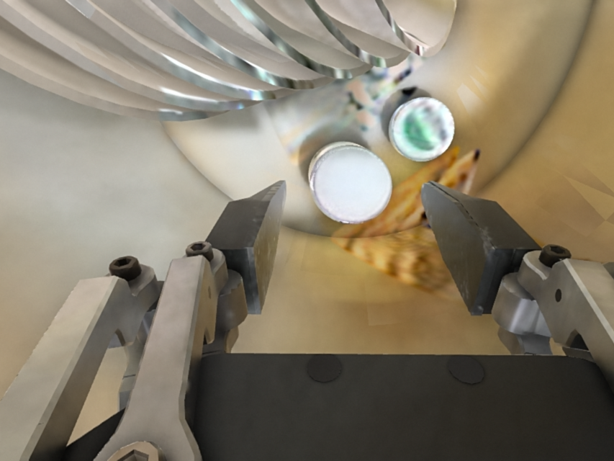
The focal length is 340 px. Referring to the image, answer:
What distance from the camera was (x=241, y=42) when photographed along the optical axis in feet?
0.39

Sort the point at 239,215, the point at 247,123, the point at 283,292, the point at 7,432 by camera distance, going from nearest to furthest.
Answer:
the point at 7,432, the point at 239,215, the point at 283,292, the point at 247,123

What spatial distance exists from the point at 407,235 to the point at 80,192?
6.05 inches

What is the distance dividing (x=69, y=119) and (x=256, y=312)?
0.12 metres

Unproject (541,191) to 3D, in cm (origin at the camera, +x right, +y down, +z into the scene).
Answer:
(11.0, -1.8, 15.4)

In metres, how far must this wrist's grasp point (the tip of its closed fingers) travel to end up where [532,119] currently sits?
0.11

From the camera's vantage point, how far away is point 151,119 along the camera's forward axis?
0.347ft

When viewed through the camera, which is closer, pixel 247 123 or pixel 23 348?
pixel 23 348

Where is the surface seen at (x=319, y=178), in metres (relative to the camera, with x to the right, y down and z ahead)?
(0.007, -0.025, 0.164)

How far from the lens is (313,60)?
9.5 cm

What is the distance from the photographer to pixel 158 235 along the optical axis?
0.496 ft

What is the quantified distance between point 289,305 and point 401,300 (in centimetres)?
5.1

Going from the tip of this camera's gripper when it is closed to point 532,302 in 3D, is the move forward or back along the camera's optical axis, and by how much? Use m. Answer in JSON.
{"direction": "back", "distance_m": 0.067}

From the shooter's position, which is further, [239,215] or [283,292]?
[283,292]

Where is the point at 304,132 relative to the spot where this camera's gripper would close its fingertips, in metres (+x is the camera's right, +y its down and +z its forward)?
(-0.020, -0.035, 0.046)

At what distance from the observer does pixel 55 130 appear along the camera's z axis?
0.14m

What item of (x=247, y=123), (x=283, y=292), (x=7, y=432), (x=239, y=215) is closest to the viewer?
(x=7, y=432)

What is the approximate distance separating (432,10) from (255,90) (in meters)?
0.09

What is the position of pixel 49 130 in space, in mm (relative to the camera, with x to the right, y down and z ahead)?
(-97, -38, 136)

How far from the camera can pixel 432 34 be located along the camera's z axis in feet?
0.41

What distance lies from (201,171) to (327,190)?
0.07m

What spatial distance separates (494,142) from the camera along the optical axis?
17.4 centimetres

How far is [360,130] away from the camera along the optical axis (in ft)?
0.59

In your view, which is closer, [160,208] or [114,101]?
[114,101]

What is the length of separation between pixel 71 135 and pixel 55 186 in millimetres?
25

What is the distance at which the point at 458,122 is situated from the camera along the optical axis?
0.17 metres

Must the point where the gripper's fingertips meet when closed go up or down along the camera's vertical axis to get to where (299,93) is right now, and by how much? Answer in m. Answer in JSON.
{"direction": "up", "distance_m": 0.053}
